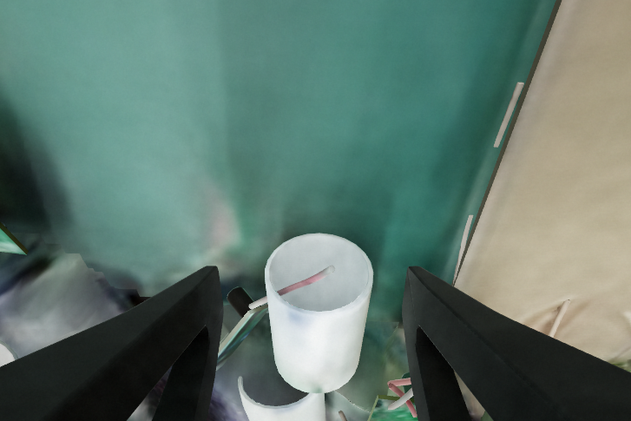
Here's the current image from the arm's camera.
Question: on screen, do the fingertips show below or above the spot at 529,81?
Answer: below

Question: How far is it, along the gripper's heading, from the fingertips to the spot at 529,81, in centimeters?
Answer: 0.6

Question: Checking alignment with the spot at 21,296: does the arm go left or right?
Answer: left

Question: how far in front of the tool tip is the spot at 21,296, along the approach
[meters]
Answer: 0.010

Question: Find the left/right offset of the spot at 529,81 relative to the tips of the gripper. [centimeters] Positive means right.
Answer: +4.3

